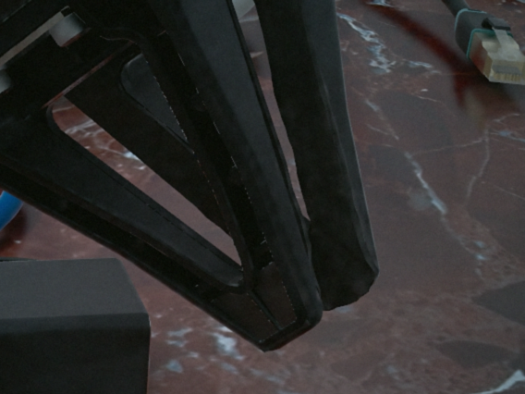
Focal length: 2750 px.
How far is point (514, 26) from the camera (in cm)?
85.5
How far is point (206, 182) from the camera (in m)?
0.513
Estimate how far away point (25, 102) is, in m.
0.491
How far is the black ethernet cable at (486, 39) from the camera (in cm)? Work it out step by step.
True size ≈ 1.6 cm
Endpoints: (465, 56), (507, 24)
Size in pixels = √((507 − 465)² + (56 − 24)²) = 53 px
Depth = focal length × true size ÷ size in pixels = 2750 × 1.6 ÷ 53 = 83.0 cm
